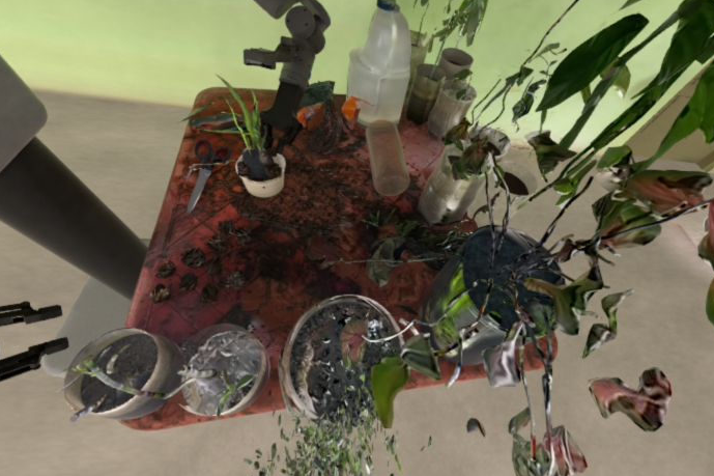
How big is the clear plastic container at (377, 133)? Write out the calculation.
Physical size ≈ 20.3 cm
Opposite edges: (376, 120), (395, 195)
Size in the image = √((395 - 376)² + (195 - 120)²) = 77 px
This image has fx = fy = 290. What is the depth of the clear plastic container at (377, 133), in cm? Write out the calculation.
Distance from the camera = focal length · physical size / size in the image = 290 · 20.3 / 77 = 76.5 cm
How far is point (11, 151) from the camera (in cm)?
42.2
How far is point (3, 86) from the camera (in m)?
0.404
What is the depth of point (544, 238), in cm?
37.5
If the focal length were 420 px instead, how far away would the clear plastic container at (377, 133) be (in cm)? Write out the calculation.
Distance from the camera = focal length · physical size / size in the image = 420 · 20.3 / 77 = 110.7 cm
